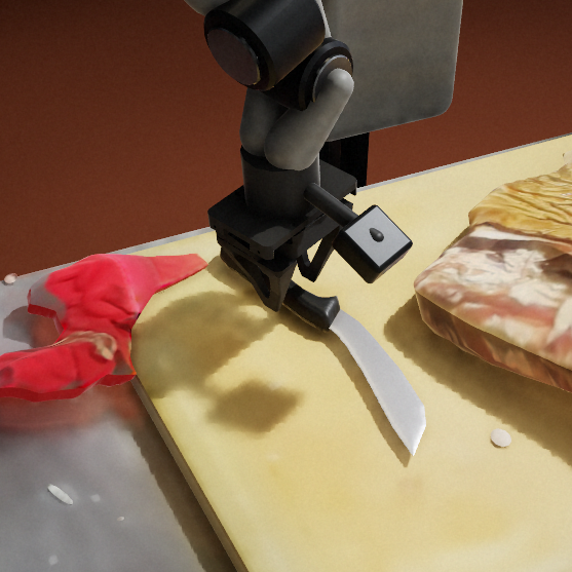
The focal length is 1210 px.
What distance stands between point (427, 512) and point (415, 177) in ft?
1.34

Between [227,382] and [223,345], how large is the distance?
0.04 metres

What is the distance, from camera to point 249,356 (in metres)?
0.95

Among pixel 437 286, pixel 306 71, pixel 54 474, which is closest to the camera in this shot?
pixel 306 71

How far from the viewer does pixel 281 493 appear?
0.84 meters

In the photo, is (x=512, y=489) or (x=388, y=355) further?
(x=388, y=355)

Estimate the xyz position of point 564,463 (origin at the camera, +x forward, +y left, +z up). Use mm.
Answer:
(863, -199, -127)

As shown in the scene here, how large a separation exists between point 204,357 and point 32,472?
0.509ft

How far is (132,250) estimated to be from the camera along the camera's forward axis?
108.8cm

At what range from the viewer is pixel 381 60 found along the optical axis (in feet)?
3.95

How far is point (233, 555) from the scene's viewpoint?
811 mm

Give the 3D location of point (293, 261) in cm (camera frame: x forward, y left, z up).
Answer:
(90.0, -0.5, 1.8)

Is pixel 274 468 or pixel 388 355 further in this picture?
pixel 388 355

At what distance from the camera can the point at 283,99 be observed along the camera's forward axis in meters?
0.85

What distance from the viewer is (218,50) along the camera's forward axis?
803mm

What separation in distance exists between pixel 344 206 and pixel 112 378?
224mm

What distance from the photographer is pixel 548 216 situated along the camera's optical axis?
100.3 cm
